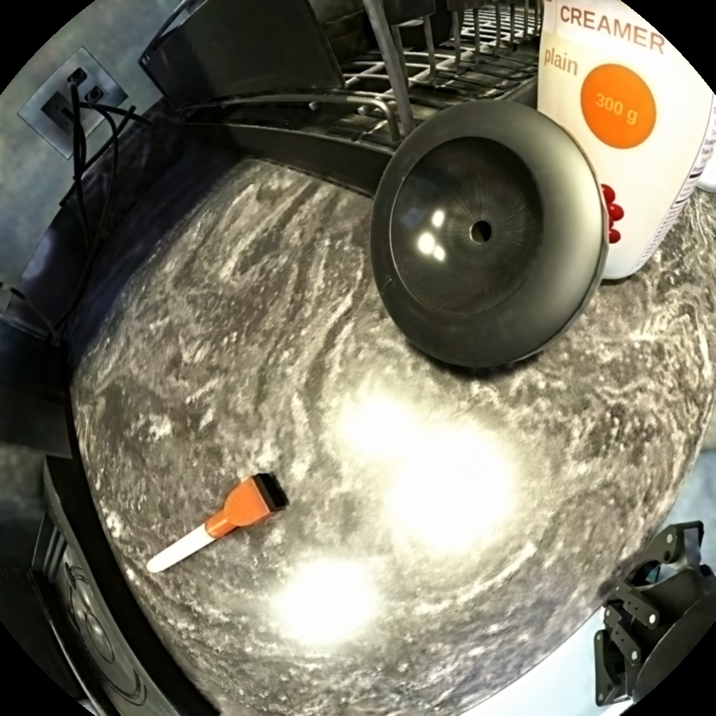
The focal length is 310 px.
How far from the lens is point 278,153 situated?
19.3 cm

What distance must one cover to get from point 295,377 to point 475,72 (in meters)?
0.308

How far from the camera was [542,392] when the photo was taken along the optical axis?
0.108 m

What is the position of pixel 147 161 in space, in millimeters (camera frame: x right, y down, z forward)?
(-307, -287, 305)

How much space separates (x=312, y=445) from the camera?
13.2cm

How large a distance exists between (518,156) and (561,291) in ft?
0.129

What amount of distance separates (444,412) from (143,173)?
497 millimetres

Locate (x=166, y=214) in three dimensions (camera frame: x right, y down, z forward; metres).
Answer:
(-0.214, -0.160, 0.269)

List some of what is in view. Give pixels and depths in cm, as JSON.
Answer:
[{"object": "orange marker", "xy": [189, 544], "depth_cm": 12.1}]

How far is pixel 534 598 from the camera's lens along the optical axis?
0.081m

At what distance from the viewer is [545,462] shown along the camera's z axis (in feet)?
0.326

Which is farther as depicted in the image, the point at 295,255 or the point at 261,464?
the point at 295,255

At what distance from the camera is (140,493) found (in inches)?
6.10

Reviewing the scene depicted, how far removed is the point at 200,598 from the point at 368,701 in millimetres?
106

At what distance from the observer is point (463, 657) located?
79mm

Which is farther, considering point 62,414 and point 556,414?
point 62,414

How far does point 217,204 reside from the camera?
231 mm
